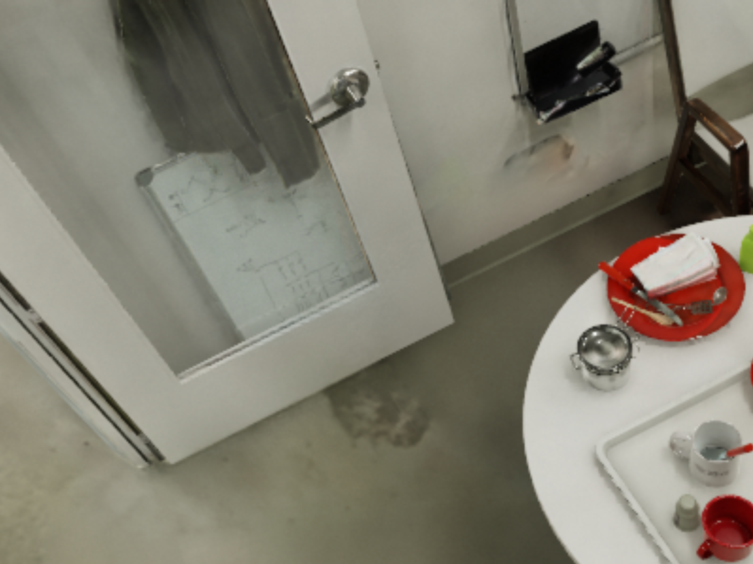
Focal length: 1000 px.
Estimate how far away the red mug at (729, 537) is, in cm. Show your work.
True size ~ 10.9 cm
Edges: (726, 562), (736, 496)
Size in pixels = sqrt((736 - 726)**2 + (562 - 496)**2) = 67 px
Distance = focal length * true size / size in pixels = 1000 * 10.9 / 67 = 162.7 cm
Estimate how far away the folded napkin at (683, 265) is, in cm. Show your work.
True size ~ 16.4 cm
Edges: (644, 288), (713, 249)
Size in pixels = sqrt((713 - 644)**2 + (288 - 249)**2) = 79 px
Distance = focal length * true size / size in pixels = 1000 * 16.4 / 79 = 207.6 cm
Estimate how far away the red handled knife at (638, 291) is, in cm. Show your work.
True size ~ 20.7 cm
Edges: (598, 262), (683, 323)
Size in pixels = sqrt((683 - 598)**2 + (323 - 262)**2) = 105 px
Distance = focal length * true size / size in pixels = 1000 * 20.7 / 105 = 197.1 cm
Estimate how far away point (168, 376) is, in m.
2.599
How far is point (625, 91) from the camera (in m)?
2.712
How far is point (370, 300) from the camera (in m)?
2.704
